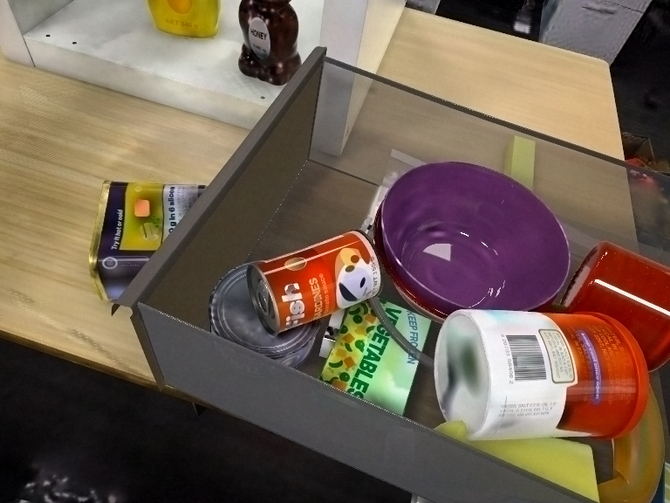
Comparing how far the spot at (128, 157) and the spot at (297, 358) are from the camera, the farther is the spot at (128, 157).
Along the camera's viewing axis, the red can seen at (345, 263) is 334 mm out.
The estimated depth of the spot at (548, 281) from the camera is 391 mm.
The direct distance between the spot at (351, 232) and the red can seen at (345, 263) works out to 33 mm.
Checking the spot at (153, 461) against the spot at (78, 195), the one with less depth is the spot at (78, 195).
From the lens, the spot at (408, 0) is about 930 mm away.
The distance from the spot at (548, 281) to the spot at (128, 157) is 416 mm.
